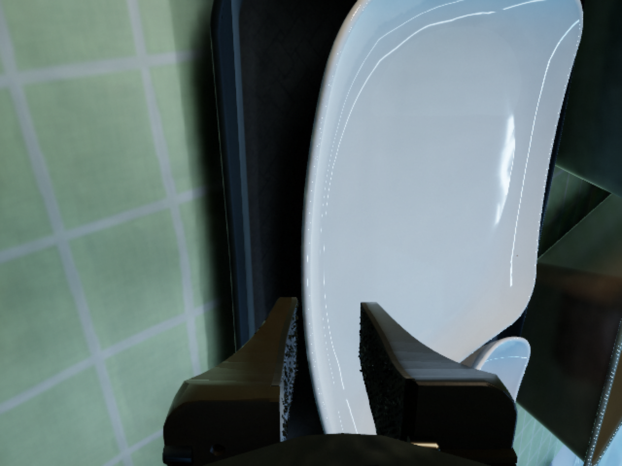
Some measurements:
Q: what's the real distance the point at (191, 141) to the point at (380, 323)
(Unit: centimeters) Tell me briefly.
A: The 3D distance between the point at (191, 141) and the point at (380, 323) comes to 9.2 centimeters.
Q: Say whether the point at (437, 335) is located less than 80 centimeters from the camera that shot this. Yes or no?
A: Yes.
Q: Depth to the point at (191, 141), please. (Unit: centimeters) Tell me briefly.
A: The range from the camera to the point at (191, 141) is 18.0 centimeters.
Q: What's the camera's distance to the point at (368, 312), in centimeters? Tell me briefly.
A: Relative to the camera, the point at (368, 312) sits at a depth of 16.1 centimeters.
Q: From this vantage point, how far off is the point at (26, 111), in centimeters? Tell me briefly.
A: The distance between the lens and the point at (26, 111) is 14.1 centimeters.
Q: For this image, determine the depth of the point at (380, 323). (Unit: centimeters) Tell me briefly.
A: The range from the camera to the point at (380, 323) is 15.2 centimeters.
